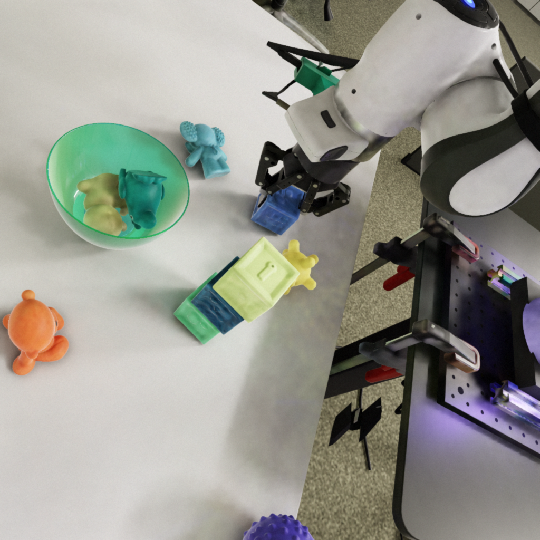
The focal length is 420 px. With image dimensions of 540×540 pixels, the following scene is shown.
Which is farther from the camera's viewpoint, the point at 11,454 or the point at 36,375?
the point at 36,375

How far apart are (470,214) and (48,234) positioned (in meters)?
0.46

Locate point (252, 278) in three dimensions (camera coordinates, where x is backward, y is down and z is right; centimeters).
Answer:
(-40.1, 0.8, -1.7)

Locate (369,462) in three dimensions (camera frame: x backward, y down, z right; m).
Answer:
(-1.285, 0.585, 0.301)

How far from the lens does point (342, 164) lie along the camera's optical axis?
49.6 cm

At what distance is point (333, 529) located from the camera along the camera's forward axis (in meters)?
1.16

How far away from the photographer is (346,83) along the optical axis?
17.25 inches

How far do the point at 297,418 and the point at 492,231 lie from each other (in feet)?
1.61

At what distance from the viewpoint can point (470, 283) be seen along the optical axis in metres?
0.63

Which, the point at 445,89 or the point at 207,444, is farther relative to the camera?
the point at 207,444

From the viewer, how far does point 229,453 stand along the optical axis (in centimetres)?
48.3

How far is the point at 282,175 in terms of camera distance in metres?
0.58

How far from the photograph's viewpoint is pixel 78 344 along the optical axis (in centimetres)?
45.5

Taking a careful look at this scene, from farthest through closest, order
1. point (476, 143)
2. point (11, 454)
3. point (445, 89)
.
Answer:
1. point (445, 89)
2. point (11, 454)
3. point (476, 143)

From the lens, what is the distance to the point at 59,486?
0.40 metres

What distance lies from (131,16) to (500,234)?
734 mm

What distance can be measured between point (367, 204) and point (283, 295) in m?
0.28
